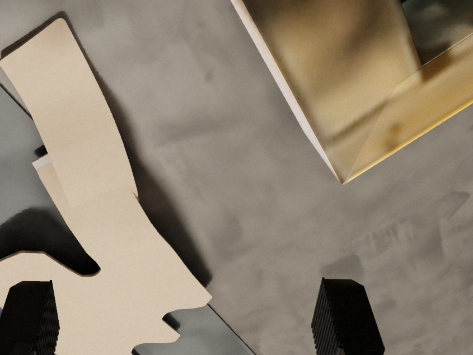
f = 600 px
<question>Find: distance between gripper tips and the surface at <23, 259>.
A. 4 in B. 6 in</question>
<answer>A. 4 in</answer>
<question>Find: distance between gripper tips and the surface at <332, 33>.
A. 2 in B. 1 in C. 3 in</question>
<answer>C. 3 in</answer>
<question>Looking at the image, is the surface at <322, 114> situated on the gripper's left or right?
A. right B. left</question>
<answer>A. right</answer>
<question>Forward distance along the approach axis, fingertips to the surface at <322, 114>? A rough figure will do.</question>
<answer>2 in</answer>
